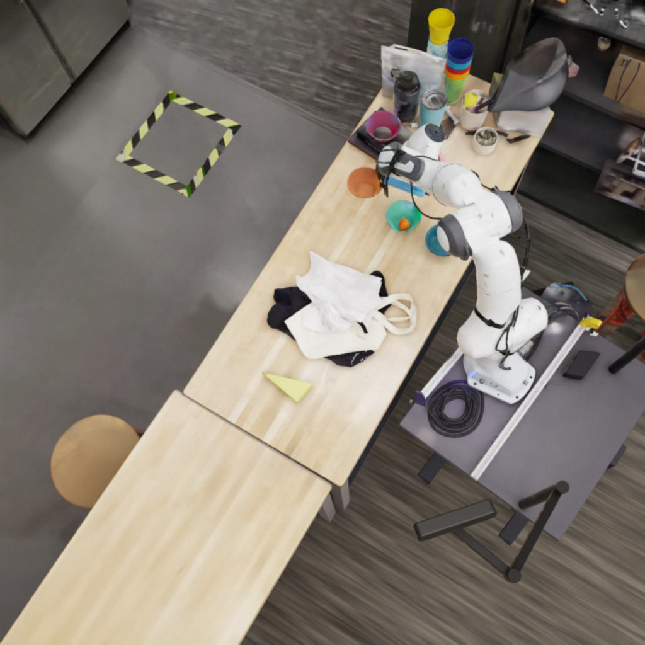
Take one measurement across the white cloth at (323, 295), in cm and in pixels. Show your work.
Real span ≈ 26.1 cm
Endpoints: (297, 285), (372, 313)
Span in pixels = √((372 - 297)² + (313 - 285)²) = 80 px
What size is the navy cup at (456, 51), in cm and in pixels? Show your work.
Real span ≈ 9.1 cm
Endpoints: (447, 51), (474, 51)
Span in pixels = 474 - 447 = 27 px
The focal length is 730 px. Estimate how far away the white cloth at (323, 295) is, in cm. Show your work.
Distance = focal length × real span / span in pixels = 730 × 26.1 / 80 = 238.2 cm
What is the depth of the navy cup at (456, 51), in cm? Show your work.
Distance = focal length × real span / span in pixels = 730 × 9.1 / 27 = 246.0 cm
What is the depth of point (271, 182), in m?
3.763
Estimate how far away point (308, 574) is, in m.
3.100
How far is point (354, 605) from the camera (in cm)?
305.2
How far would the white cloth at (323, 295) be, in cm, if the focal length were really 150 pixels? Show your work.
Distance = focal length × real span / span in pixels = 150 × 26.1 / 80 = 48.9 cm
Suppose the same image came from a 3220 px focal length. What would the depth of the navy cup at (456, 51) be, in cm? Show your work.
Distance = focal length × real span / span in pixels = 3220 × 9.1 / 27 = 1085.3 cm
